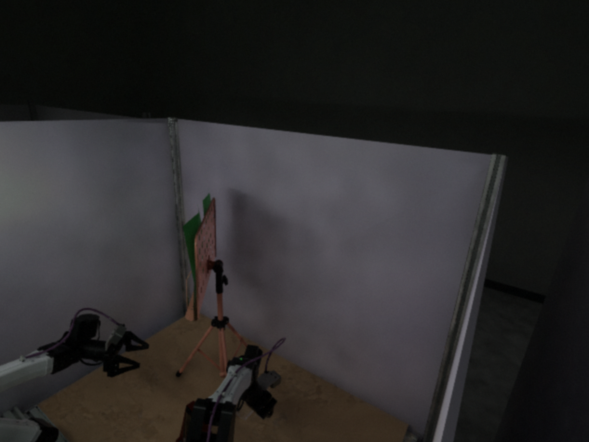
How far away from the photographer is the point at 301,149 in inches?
43.55

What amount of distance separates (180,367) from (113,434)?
0.317m

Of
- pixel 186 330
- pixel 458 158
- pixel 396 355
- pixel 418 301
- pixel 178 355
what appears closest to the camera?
pixel 458 158

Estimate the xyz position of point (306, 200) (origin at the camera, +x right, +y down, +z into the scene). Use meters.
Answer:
(0.042, -0.071, 1.152)

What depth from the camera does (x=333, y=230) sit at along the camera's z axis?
1125 millimetres

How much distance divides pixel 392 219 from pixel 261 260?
1.888 feet

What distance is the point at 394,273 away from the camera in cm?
104.4

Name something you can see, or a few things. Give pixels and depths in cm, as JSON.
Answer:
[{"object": "pink music stand", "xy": [206, 232], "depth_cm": 107.1}]

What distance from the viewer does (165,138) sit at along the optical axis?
1.404m

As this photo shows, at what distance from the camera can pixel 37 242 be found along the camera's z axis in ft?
3.624

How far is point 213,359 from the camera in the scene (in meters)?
1.405

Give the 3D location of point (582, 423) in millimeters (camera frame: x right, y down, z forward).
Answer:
(356, 250, 413)

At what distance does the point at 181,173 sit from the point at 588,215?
137.0 centimetres

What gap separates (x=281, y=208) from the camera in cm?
122.4

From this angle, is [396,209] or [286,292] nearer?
[396,209]

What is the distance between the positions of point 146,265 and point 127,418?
23.14 inches

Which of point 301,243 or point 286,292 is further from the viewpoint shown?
point 286,292

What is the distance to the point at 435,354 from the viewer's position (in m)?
1.047
